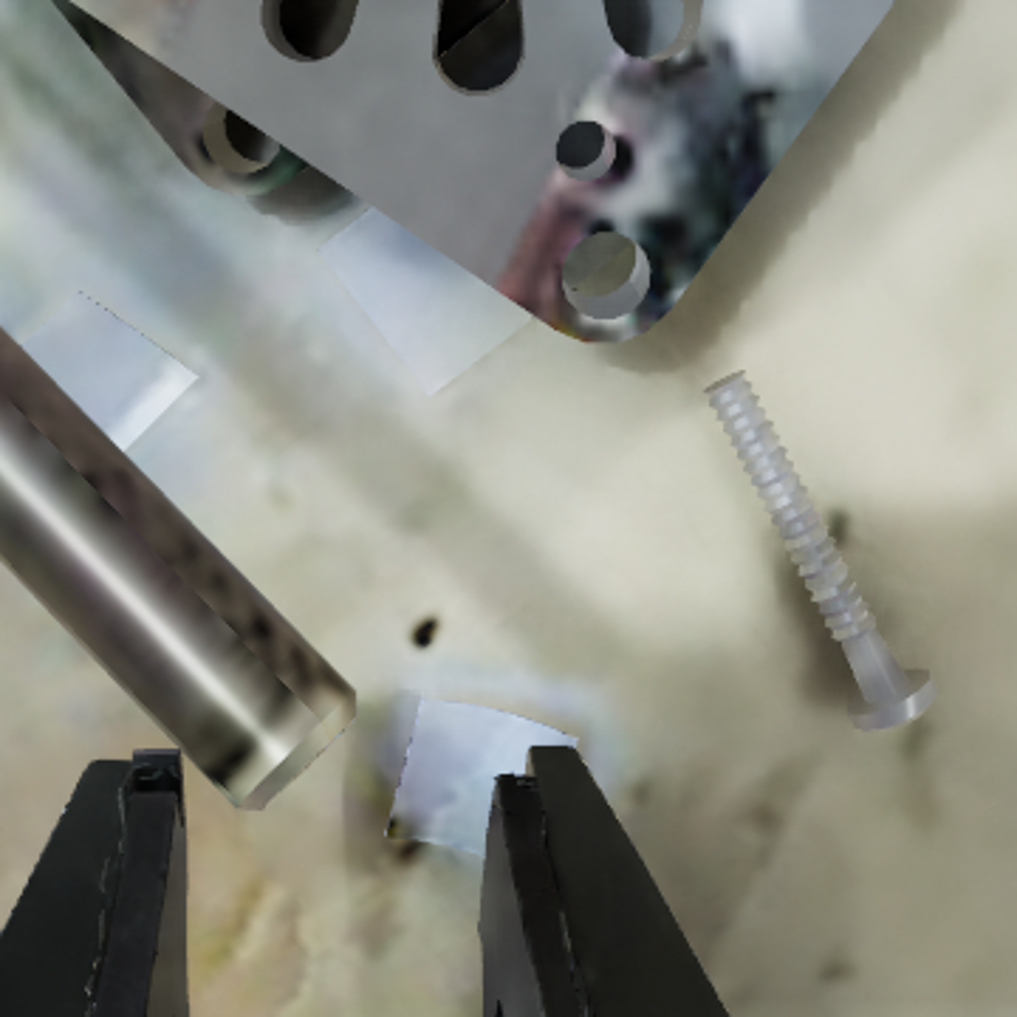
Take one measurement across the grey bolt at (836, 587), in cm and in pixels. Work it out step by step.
Real size ≈ 3.1 cm
Edges: (730, 376), (905, 725)
Apparent size = sqrt((905 - 730)^2 + (725 - 376)^2) = 390 px
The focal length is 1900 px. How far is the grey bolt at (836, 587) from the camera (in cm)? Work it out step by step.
Distance from the camera = focal length * real size / apparent size = 1900 * 3.1 / 390 = 15.1 cm
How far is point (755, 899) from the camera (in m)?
0.16
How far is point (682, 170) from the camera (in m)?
0.13
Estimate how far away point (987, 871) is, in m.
0.16
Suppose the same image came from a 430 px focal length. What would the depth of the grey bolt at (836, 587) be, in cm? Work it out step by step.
Distance from the camera = focal length * real size / apparent size = 430 * 3.1 / 390 = 3.4 cm
